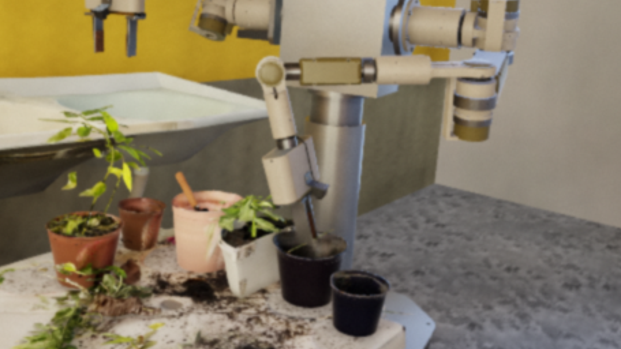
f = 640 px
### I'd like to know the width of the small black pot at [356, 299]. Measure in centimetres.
9.0 centimeters

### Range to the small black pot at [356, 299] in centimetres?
105.3 centimeters

